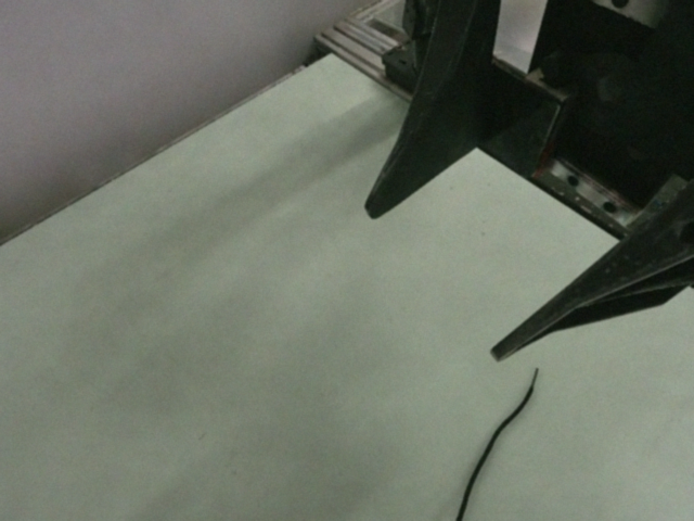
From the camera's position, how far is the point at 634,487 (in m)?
0.295

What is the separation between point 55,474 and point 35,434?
60 mm

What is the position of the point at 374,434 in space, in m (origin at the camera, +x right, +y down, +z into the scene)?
(0.026, 0.161, 0.351)

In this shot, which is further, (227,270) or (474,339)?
(227,270)

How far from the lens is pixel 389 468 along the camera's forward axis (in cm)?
33.5

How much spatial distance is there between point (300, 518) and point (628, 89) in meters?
0.370

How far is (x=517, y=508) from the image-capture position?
30.2 centimetres

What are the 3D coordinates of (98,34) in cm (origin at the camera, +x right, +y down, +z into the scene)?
(-37.0, -33.6, 56.4)

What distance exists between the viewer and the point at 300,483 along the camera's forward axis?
0.342 meters

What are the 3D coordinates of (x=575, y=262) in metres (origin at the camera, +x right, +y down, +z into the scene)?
(0.241, 0.002, 0.401)

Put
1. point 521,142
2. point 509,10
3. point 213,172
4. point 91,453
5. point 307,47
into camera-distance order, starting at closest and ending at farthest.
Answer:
1. point 521,142
2. point 91,453
3. point 213,172
4. point 509,10
5. point 307,47

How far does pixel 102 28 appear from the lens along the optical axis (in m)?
0.563

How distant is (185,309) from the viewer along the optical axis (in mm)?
469

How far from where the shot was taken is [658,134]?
0.130 metres

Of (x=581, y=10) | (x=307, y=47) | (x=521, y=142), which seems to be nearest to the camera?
(x=581, y=10)

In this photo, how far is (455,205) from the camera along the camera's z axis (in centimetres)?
47.0

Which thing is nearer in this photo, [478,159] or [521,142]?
[521,142]

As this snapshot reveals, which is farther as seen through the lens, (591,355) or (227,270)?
(227,270)

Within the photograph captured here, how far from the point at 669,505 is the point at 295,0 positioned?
842 mm

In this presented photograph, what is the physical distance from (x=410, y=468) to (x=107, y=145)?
0.699 m

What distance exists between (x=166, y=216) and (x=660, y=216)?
58.1cm

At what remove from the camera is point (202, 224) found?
0.542m

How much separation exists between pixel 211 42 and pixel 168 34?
71 millimetres
